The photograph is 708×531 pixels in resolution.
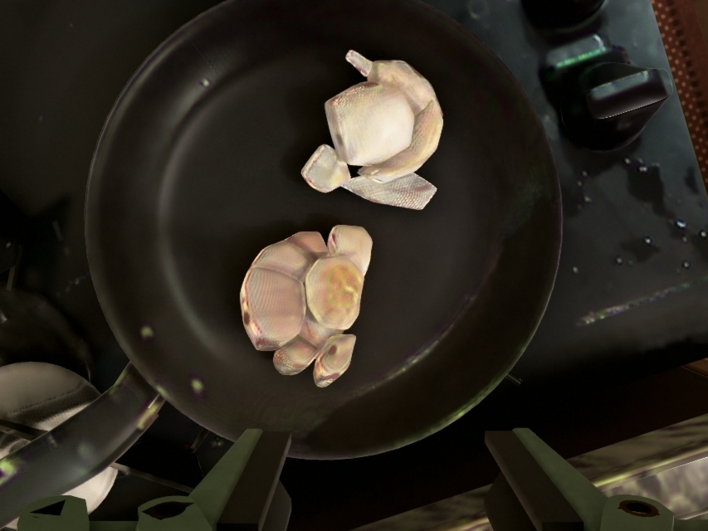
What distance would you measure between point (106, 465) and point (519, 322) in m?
0.170

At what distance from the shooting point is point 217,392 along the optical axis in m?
0.243

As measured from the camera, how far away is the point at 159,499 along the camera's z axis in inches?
4.03

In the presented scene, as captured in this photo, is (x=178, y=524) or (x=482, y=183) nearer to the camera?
(x=178, y=524)

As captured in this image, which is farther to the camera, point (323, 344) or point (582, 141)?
point (582, 141)

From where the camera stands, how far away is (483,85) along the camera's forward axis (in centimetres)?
23.1

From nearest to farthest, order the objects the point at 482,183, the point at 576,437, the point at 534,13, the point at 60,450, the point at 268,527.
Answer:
the point at 268,527
the point at 60,450
the point at 482,183
the point at 534,13
the point at 576,437

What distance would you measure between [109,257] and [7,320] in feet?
0.345

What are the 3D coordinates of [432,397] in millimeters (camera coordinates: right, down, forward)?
(32, 54, 241)

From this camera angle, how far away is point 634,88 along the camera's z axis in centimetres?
26.2

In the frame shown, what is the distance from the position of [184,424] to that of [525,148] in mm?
213

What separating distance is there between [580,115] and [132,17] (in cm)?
22.4

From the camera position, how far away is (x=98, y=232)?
22.8 cm

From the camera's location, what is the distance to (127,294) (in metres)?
0.237

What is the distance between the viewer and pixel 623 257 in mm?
293

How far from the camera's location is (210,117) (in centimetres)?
25.1

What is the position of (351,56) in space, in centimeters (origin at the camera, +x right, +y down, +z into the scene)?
(-0.1, -8.2, 22.7)

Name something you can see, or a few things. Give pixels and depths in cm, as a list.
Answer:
- black gas stove knob [593, 94]: 26.2 cm
